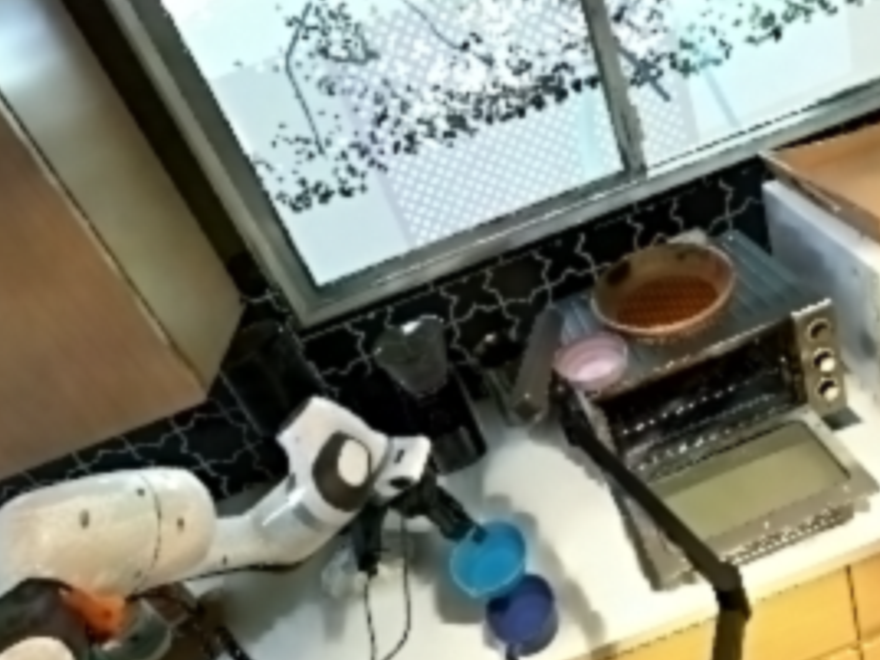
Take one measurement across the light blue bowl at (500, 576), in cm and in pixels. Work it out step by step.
Real size: about 11.9 cm
Edges: (462, 587), (521, 529)
Size in the image = sqrt((521 - 462)^2 + (587 - 529)^2) = 83 px
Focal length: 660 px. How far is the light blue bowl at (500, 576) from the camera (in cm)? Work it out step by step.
Depth = focal length * real size / size in the image = 660 * 11.9 / 83 = 94.6 cm
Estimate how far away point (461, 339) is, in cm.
144.4
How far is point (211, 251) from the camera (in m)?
1.255
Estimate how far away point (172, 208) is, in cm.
116.4
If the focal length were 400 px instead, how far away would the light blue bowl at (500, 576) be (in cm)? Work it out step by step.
Depth = focal length * real size / size in the image = 400 * 11.9 / 83 = 57.3 cm
